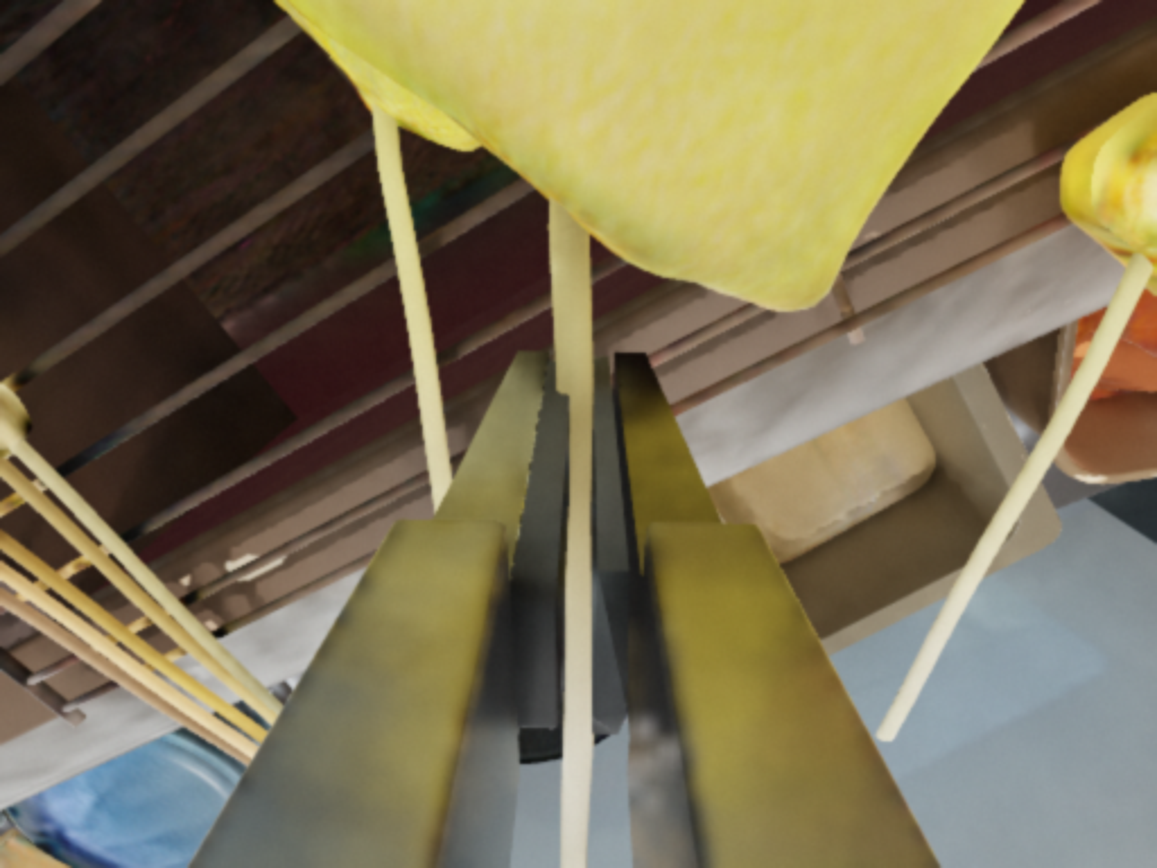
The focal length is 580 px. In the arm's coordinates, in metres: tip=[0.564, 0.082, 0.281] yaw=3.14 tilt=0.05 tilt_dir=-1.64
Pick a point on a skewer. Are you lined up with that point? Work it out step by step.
Skewer: pixel (73, 534)
Spot straight below the gripper: (583, 235)
Error right in the picture ≈ -0.119 m
Error up in the picture ≈ -0.050 m
Picture right, in the arm's axes = (cos(yaw), sin(yaw)) = (cos(3.14), sin(3.14)) = (-1.000, 0.002)
Picture up, in the arm's axes = (-sin(yaw), cos(yaw)) = (-0.002, -1.000)
Move = error right × picture right + error up × picture up = -0.119 × (-1.000, 0.002) + (-0.050) × (-0.002, -1.000) = (0.119, 0.050) m
Target = tip + move = (0.564, 0.082) + (0.119, 0.050) = (0.683, 0.132) m
Distance to move = √(0.119² + 0.050²) = 0.129 m
Lined up (within 0.02 m)? 0.129 ≥ 0.02, so no
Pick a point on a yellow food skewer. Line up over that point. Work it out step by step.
Yellow food skewer: pixel (1121, 181)
Spot straight below the gripper: (583, 235)
Error right in the picture ≈ 0.089 m
Error up in the picture ≈ 0.028 m
Picture right, in the arm's axes = (cos(yaw), sin(yaw)) = (cos(3.14), sin(3.14)) = (-1.000, 0.002)
Picture up, in the arm's axes = (-sin(yaw), cos(yaw)) = (-0.002, -1.000)
Move = error right × picture right + error up × picture up = 0.089 × (-1.000, 0.002) + 0.028 × (-0.002, -1.000) = (-0.089, -0.028) m
Target = tip + move = (0.564, 0.082) + (-0.089, -0.028) = (0.475, 0.054) m
Distance to move = √((-0.089)² + (-0.028)²) = 0.093 m
Already lined up (within 0.02 m)? 0.093 ≥ 0.02, so no
